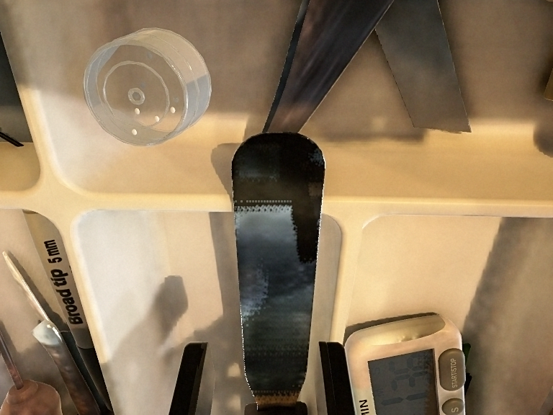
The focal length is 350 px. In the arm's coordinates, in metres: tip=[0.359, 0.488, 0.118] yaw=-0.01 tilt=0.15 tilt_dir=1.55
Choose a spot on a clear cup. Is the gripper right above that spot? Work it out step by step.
Clear cup: pixel (163, 79)
Going straight down, the gripper lands at: (267, 301)
Gap right in the picture ≈ -0.031 m
Gap up in the picture ≈ 0.076 m
Picture right, in the arm's axes = (cos(yaw), sin(yaw)) = (cos(-0.01), sin(-0.01)) = (1.000, -0.010)
Picture up, in the arm's axes = (-sin(yaw), cos(yaw)) = (0.010, 1.000)
Move = gap right × picture right + gap up × picture up = -0.031 × (1.000, -0.010) + 0.076 × (0.010, 1.000) = (-0.030, 0.076) m
Target = tip + move = (0.359, 0.488) + (-0.030, 0.076) = (0.329, 0.564) m
Distance to move = √((-0.030)² + 0.076²) = 0.082 m
Lined up (within 0.02 m)? 0.082 ≥ 0.02, so no
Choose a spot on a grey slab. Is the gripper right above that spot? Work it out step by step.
Grey slab: pixel (426, 76)
Going straight down, the gripper lands at: (267, 301)
Gap right in the picture ≈ 0.058 m
Gap up in the picture ≈ 0.074 m
Picture right, in the arm's axes = (cos(yaw), sin(yaw)) = (cos(-0.01), sin(-0.01)) = (1.000, -0.010)
Picture up, in the arm's axes = (-sin(yaw), cos(yaw)) = (0.010, 1.000)
Move = gap right × picture right + gap up × picture up = 0.058 × (1.000, -0.010) + 0.074 × (0.010, 1.000) = (0.059, 0.073) m
Target = tip + move = (0.359, 0.488) + (0.059, 0.073) = (0.418, 0.561) m
Distance to move = √(0.059² + 0.073²) = 0.094 m
Lined up (within 0.02 m)? 0.094 ≥ 0.02, so no
